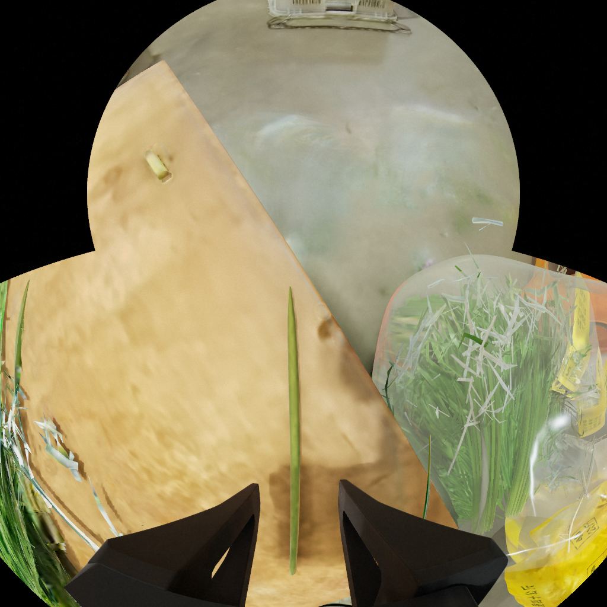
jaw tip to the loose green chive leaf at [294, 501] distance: 0.8 in
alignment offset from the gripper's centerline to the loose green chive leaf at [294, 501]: left: 0.1 in and down: 0.6 in
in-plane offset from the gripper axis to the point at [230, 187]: left: 1.4 in and up: 5.5 in
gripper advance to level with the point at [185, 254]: 1.0 in
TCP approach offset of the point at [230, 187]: 1.1 in
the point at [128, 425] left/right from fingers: left: 3.5 in
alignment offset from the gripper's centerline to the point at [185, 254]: left: 2.2 in and up: 4.1 in
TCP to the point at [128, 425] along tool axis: 0.6 in
